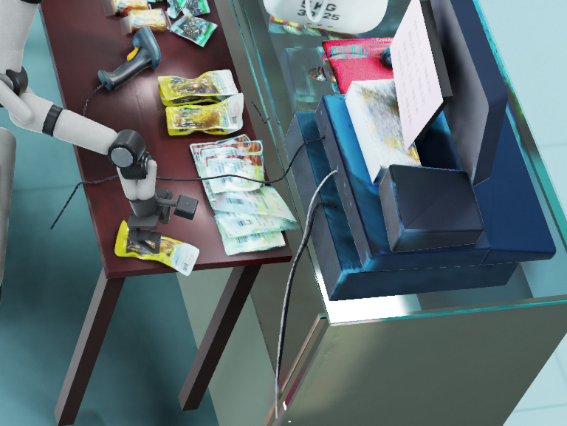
Query: Say the depth of the handheld scanner at (144,40).
[a] 7.79 m
[b] 4.77 m
[c] 1.79 m
[d] 2.92 m
Result: b
Query: How far is the dark till terminal at (458,112) away from the yellow snack packet at (210,81)?
[a] 0.65 m
[b] 0.37 m
Result: a
Query: What is the depth value of point (245,144)?
[a] 9.94 m
[b] 4.74 m
Result: b
Query: Distance of the yellow snack packet at (210,81) from camera < 7.6 m?
[a] Yes
[b] No
Result: a
Query: If you measured from the camera, how much farther would point (66,280) be than point (94,185)?
[a] 0.77 m
[b] 1.25 m
Result: a
